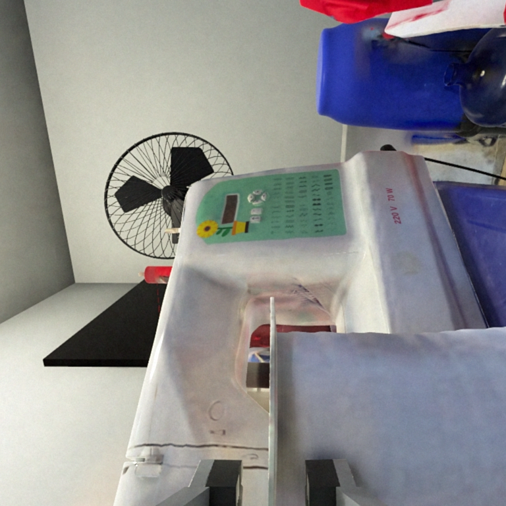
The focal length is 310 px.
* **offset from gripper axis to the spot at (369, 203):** right 0.097m, then up 0.148m
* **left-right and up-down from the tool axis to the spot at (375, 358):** right 0.044m, then up 0.036m
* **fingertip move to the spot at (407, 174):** right 0.145m, then up 0.186m, then forward 0.225m
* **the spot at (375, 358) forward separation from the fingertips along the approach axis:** 0.021m
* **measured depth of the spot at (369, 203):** 0.331m
